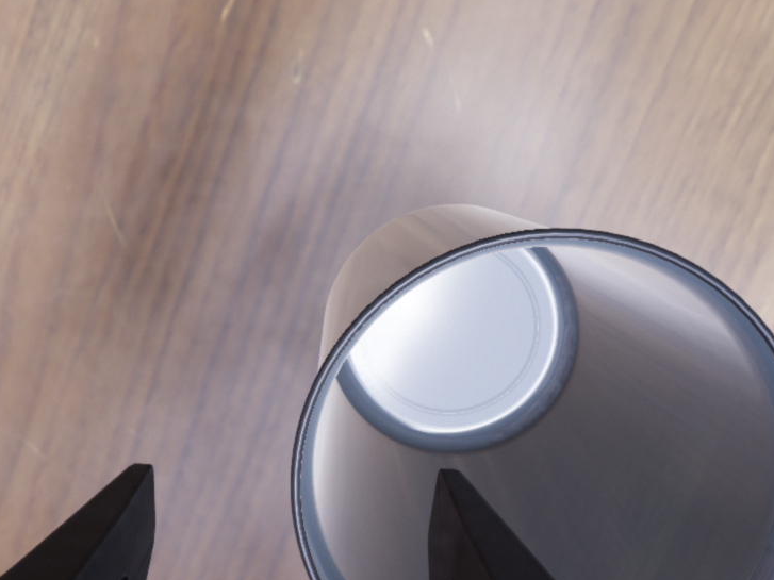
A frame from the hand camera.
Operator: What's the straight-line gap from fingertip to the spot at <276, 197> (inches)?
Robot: Something like 4.1 in.
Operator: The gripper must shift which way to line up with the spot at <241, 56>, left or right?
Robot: My answer: left.
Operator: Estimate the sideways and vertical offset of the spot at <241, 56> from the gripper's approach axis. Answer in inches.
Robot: Go 0.8 in to the left and 1.6 in up.
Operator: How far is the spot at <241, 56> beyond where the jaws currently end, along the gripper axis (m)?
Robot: 0.114 m more.
